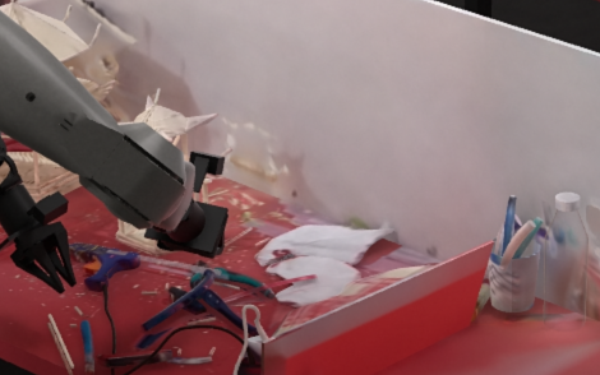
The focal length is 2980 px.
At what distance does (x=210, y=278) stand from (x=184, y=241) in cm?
23.0

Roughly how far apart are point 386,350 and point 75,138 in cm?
77.2

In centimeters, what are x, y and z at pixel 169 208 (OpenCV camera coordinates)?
(-15.2, 2.4, 346.4)

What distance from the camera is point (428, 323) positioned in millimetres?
4071

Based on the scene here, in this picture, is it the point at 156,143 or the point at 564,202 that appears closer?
the point at 156,143

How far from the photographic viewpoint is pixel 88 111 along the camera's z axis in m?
3.410

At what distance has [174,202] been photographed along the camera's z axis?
346.4 centimetres

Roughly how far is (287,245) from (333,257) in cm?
7.6

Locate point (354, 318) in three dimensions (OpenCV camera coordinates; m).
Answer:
(0.072, 0.173, 3.937)

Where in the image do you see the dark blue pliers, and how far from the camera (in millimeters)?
[207, 294], 4206 millimeters

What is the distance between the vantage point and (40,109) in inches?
133.77

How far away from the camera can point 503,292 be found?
164.24 inches

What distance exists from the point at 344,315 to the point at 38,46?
68.8 centimetres

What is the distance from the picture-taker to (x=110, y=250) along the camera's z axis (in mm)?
4341

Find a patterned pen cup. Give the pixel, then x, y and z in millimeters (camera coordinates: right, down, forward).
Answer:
[517, 288], at (304, 142, 4165)

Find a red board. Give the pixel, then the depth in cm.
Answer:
[427, 318], 406.3 cm

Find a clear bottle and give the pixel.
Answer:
[558,246]

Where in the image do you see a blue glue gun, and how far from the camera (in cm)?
[107, 262], 430.6 cm

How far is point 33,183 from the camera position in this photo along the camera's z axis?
4584 millimetres

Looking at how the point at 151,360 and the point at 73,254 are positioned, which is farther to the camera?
the point at 73,254

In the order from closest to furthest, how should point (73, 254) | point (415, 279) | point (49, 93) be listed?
point (49, 93) < point (415, 279) < point (73, 254)

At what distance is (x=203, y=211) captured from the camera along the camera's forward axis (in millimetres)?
4015
